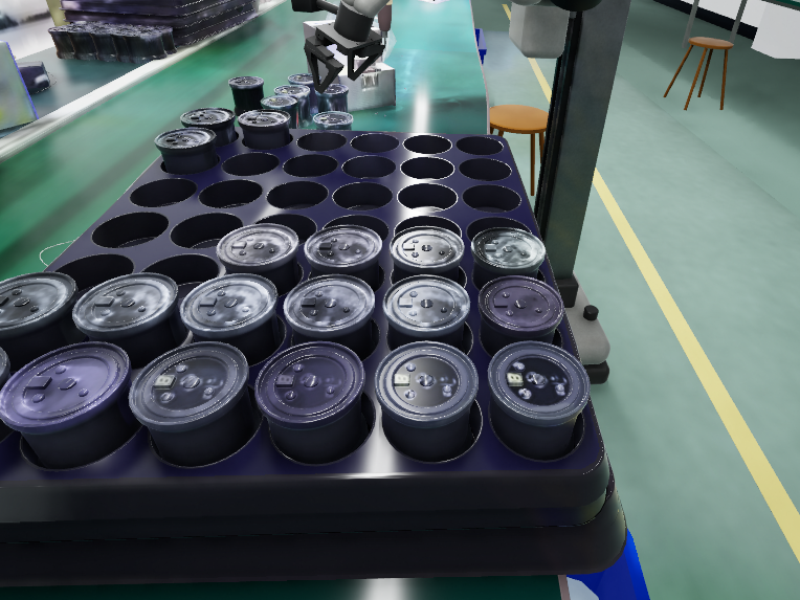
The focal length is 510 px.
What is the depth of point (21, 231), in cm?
72.2
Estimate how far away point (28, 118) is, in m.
1.022
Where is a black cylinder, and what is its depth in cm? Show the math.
Pixel: (265, 126)
Opposite edges: (242, 129), (288, 129)
Size in the image = 288 − 242 = 46 px
Actual size ≈ 6.2 cm
Depth = focal length × actual size ÷ size in the image = 510 × 6.2 ÷ 46 = 68.7 cm
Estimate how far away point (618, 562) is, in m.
0.659
